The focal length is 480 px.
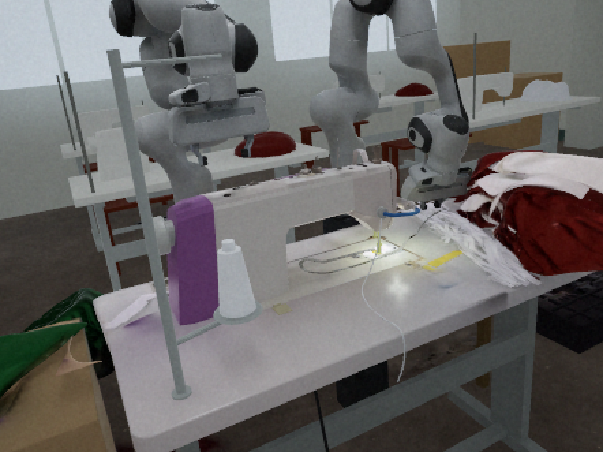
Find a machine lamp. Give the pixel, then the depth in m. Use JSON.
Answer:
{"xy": [407, 206], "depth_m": 1.134}

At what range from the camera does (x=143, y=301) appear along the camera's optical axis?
1072 millimetres

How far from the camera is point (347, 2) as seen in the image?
1290 mm

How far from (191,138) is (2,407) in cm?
61.0

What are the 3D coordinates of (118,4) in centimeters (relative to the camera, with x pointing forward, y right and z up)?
(117.9, -46.0, 55.3)

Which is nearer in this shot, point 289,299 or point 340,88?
point 289,299

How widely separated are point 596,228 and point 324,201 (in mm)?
575

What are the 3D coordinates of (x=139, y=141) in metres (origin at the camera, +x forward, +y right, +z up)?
(1.172, -0.400, 0.209)

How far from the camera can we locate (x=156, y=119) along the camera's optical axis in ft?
3.854

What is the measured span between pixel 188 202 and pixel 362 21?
74.2cm

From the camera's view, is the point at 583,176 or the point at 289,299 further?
the point at 583,176

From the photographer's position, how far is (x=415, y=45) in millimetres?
1221

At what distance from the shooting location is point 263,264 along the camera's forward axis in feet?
3.306

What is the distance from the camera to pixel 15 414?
866mm

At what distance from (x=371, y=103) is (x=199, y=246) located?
2.559ft

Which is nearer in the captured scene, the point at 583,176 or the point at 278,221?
the point at 278,221

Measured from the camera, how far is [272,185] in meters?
0.996

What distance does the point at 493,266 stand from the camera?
3.453ft
